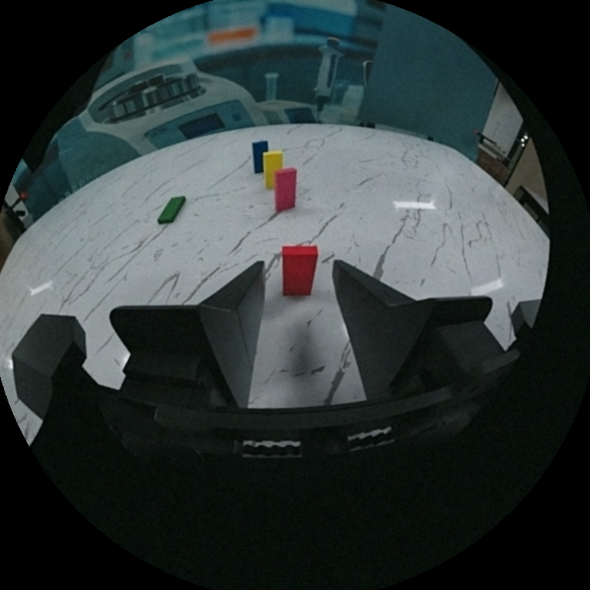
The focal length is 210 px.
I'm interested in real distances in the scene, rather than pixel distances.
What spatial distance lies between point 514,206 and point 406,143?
0.372 meters

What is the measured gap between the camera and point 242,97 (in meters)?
0.418

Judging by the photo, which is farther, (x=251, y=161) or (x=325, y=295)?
(x=251, y=161)

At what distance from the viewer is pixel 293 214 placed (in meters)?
0.195

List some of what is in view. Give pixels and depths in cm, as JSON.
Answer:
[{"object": "red domino", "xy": [295, 261], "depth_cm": 11.5}, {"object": "green domino", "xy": [164, 217], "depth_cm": 18.4}, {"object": "crimson domino", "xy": [283, 188], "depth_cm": 17.5}]

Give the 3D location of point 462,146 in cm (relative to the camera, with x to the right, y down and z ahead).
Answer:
(87.3, -77.3, 64.9)

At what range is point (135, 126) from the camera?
0.370 meters

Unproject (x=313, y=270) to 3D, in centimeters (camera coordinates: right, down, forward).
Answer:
(1.1, -1.5, 12.3)

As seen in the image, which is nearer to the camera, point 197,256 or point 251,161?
point 197,256

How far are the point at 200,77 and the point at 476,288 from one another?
758 millimetres

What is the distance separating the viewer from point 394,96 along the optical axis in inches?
17.62

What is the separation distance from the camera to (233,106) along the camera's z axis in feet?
1.448

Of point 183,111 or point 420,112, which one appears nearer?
point 183,111

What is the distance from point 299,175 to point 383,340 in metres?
0.244

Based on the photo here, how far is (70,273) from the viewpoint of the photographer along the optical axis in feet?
0.501

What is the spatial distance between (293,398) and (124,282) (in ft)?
0.573

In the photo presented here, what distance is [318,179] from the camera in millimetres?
237

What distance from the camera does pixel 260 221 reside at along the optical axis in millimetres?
188
